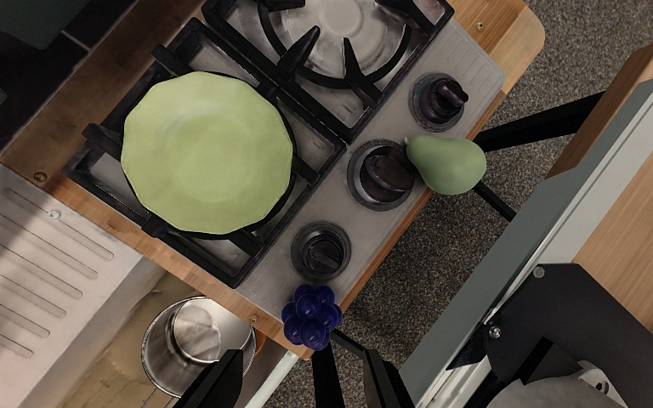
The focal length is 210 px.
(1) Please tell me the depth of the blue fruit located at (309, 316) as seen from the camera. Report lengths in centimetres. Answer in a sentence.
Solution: The blue fruit located at (309, 316) is at a depth of 14.3 centimetres.
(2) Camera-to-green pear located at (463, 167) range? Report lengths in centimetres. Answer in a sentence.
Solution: The range from the camera to the green pear located at (463, 167) is 14.1 centimetres.
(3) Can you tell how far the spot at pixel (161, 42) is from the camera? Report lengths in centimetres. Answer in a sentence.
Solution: From the lens, the spot at pixel (161, 42) is about 16.0 centimetres away.
